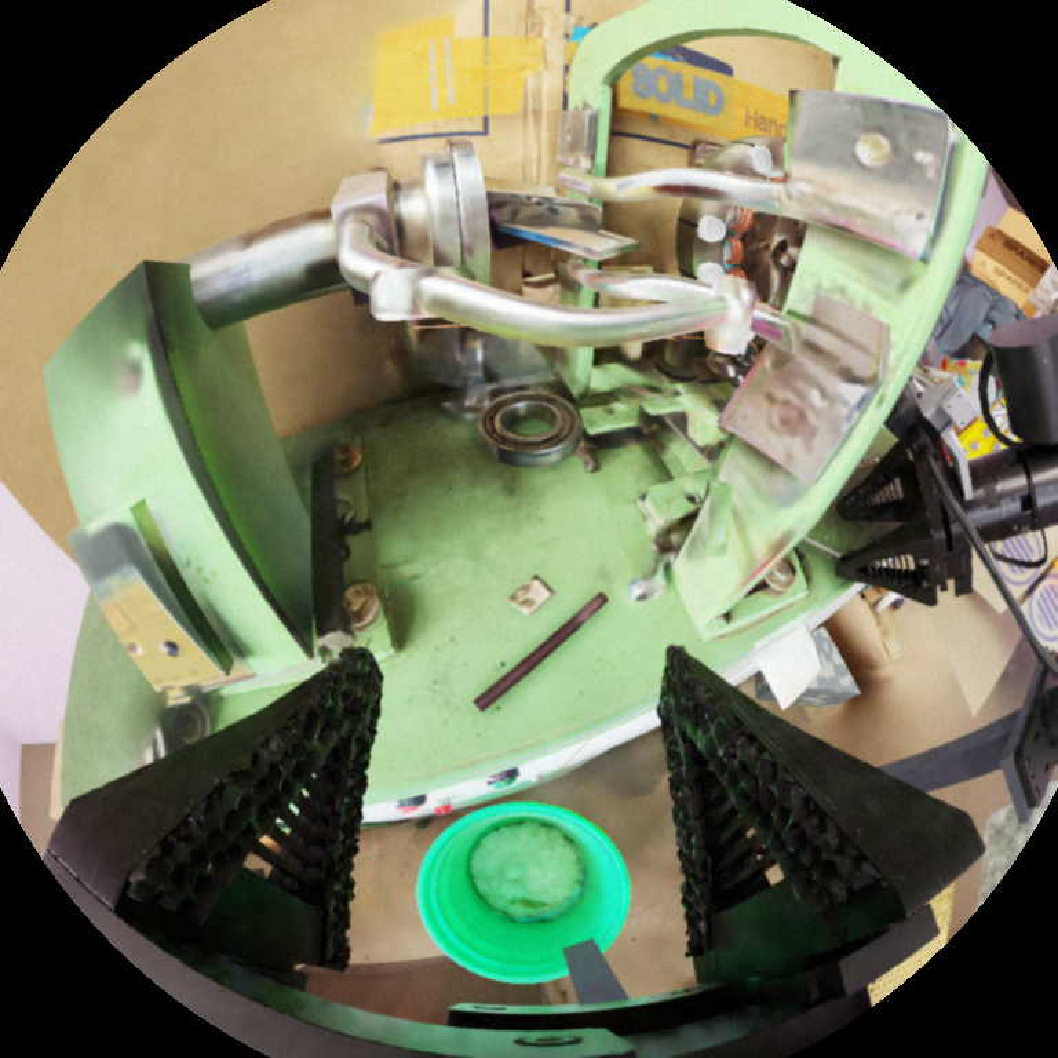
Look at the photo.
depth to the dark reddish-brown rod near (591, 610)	8.6 in
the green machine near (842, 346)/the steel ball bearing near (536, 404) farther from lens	The steel ball bearing
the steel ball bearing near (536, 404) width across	3.1 in
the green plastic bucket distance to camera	13.4 in
